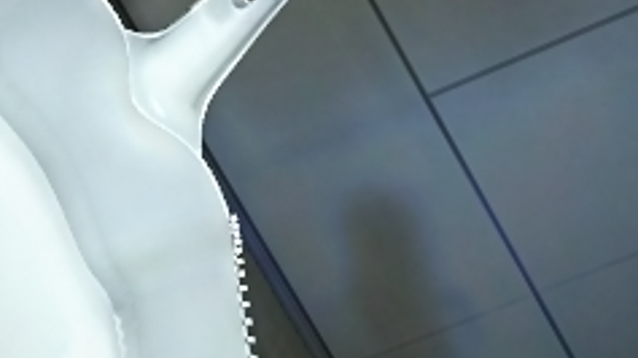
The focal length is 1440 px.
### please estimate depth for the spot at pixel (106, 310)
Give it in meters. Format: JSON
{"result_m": 0.561}

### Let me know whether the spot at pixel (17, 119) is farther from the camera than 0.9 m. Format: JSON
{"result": false}

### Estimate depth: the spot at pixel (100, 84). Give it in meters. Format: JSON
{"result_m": 0.547}

